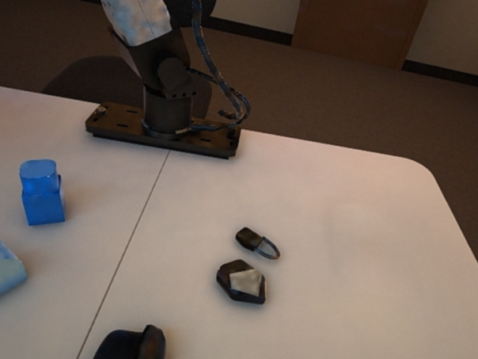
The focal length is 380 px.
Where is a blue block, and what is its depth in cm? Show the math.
Position in the image: (39, 203)
Endpoints: (38, 159), (46, 224)
Size in the image = sqrt((46 - 38)**2 + (224 - 159)**2) = 65 px
Physical size ~ 6.5 cm
Depth = focal length * physical size / size in the image = 380 * 6.5 / 65 = 38.0 cm
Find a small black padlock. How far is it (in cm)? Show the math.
Position in the image: (252, 238)
Endpoints: (237, 233), (280, 256)
Size in the image = sqrt((280 - 237)**2 + (256 - 233)**2) = 49 px
Physical size ~ 5.2 cm
Depth = focal length * physical size / size in the image = 380 * 5.2 / 49 = 40.3 cm
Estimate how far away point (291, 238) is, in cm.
43.5
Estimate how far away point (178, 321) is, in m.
0.329
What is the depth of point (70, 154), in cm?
47.1
